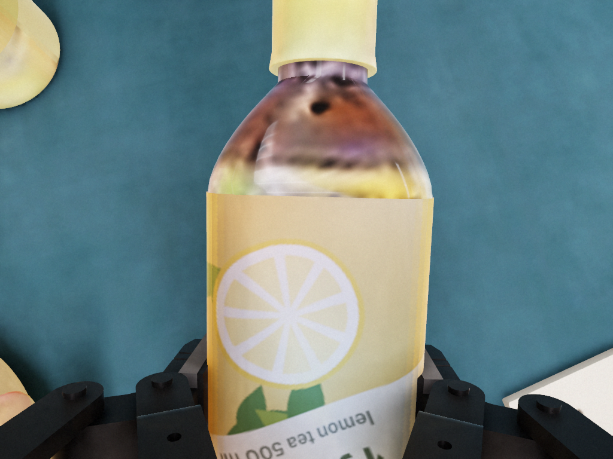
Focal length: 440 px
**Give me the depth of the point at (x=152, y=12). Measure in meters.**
0.222 meters

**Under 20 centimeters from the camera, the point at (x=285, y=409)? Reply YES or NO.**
YES

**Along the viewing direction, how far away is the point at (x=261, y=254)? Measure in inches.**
4.1 inches

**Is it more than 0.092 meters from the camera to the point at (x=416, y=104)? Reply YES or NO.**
YES

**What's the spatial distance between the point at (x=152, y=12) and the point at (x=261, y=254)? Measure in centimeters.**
17.7 centimeters

